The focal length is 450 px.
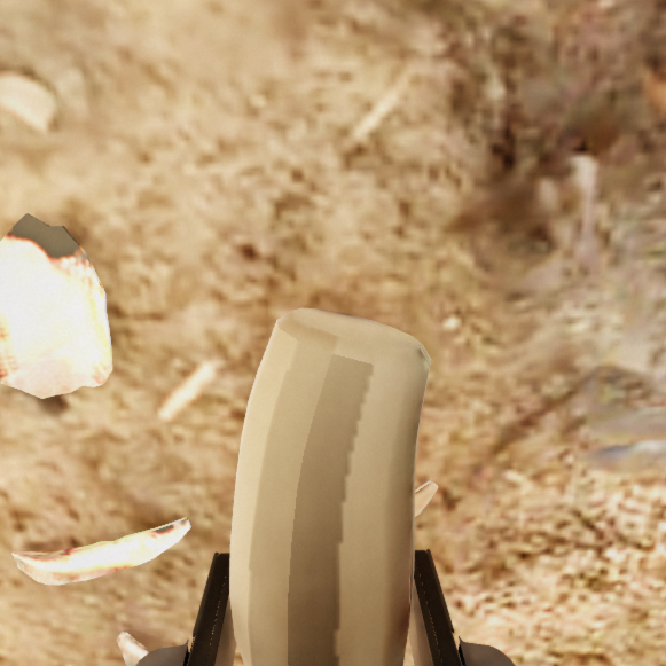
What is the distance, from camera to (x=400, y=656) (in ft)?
0.375

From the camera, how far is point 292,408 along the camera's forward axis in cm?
9.4

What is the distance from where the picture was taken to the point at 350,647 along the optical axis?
3.96 inches

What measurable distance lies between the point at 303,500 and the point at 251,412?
2.3cm

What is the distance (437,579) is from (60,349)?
12.0 centimetres

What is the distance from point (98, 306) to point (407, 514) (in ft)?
0.309

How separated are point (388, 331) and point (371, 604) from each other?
0.200 feet

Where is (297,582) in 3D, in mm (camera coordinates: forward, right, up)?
(97, -8, -53)

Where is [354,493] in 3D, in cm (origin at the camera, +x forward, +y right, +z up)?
(9.4, 0.4, -3.3)

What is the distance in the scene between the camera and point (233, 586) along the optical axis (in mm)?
111

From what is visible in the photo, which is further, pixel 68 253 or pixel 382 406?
pixel 68 253

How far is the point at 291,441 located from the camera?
94 millimetres

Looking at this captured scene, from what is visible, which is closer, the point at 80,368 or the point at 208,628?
the point at 208,628

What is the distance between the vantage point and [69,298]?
120mm

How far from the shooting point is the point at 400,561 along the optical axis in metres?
0.106

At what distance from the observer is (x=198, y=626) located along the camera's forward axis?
0.352 ft

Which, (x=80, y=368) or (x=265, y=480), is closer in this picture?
(x=265, y=480)
